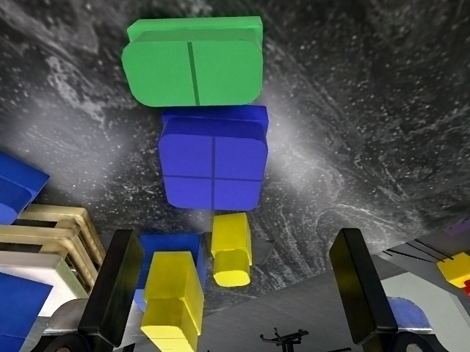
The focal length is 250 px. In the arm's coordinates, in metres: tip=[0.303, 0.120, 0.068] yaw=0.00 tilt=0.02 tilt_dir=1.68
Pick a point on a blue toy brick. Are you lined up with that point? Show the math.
Blue toy brick: at (203, 143)
Spot straight below the gripper: (237, 167)
Offset right in the picture: about -0.018 m
Offset up in the picture: about 0.017 m
Picture right, in the arm's axes = (cos(yaw), sin(yaw)) = (cos(0.00), sin(0.00)) = (1.000, 0.000)
Picture up, in the arm's axes = (-sin(yaw), cos(yaw)) = (0.000, 1.000)
Move = offset right * picture right + offset up * picture up = -0.018 * (1.000, 0.000) + 0.017 * (0.000, 1.000) = (-0.018, 0.017) m
Target = tip + move = (0.303, 0.120) + (-0.018, 0.017) = (0.285, 0.137) m
Distance to move = sqrt((-0.018)^2 + 0.017^2) = 0.025 m
Lined up (within 0.02 m)? 0.025 >= 0.02, so no
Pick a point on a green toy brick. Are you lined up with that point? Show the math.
Green toy brick: at (192, 55)
Spot straight below the gripper: (237, 167)
Offset right in the picture: about -0.019 m
Offset up in the picture: about 0.062 m
Picture right, in the arm's axes = (cos(yaw), sin(yaw)) = (cos(0.00), sin(0.00)) = (1.000, 0.000)
Picture up, in the arm's axes = (-sin(yaw), cos(yaw)) = (0.000, 1.000)
Move = offset right * picture right + offset up * picture up = -0.019 * (1.000, 0.000) + 0.062 * (0.000, 1.000) = (-0.019, 0.062) m
Target = tip + move = (0.303, 0.120) + (-0.019, 0.062) = (0.284, 0.182) m
Distance to move = sqrt((-0.019)^2 + 0.062^2) = 0.065 m
Lined up (within 0.02 m)? 0.065 >= 0.02, so no
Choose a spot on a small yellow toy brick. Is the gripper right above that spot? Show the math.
Small yellow toy brick: at (238, 247)
Spot straight below the gripper: (237, 167)
Offset right in the picture: about 0.001 m
Offset up in the picture: about -0.089 m
Picture right, in the arm's axes = (cos(yaw), sin(yaw)) = (cos(0.00), sin(0.00)) = (1.000, 0.000)
Picture up, in the arm's axes = (-sin(yaw), cos(yaw)) = (0.000, 1.000)
Move = offset right * picture right + offset up * picture up = 0.001 * (1.000, 0.000) + (-0.089) * (0.000, 1.000) = (0.001, -0.089) m
Target = tip + move = (0.303, 0.120) + (0.001, -0.089) = (0.304, 0.031) m
Distance to move = sqrt(0.001^2 + (-0.089)^2) = 0.089 m
Lined up (within 0.02 m)? 0.089 >= 0.02, so no
